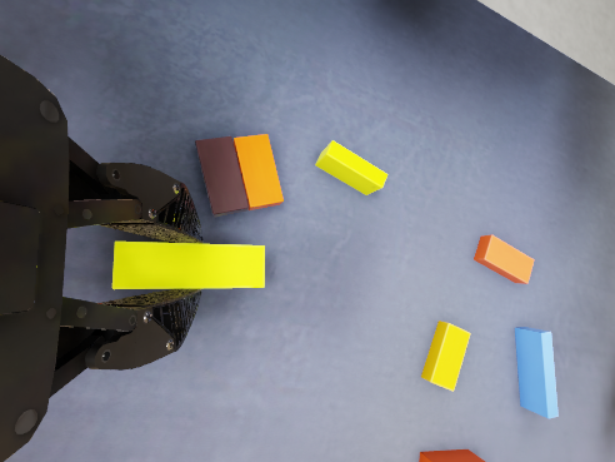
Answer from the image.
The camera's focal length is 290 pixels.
need width of the orange block near (264, 175)
Roughly is fine. -> 1 inch.
Please work out how wide the long yellow block near (170, 263) is. Roughly is fine. -> 1 inch.
gripper aperture needed for the dark brown block near (229, 197)? Roughly is fine. -> 1 inch.
Which one is more in the foreground, the golden yellow block near (435, 372) or the dark brown block near (229, 197)? -> The dark brown block.
real length of the blue block near (529, 353)? Roughly is fine. -> 3 inches.
Report the longest visible dimension of the orange block near (264, 175). Roughly is fine. -> 2 inches.
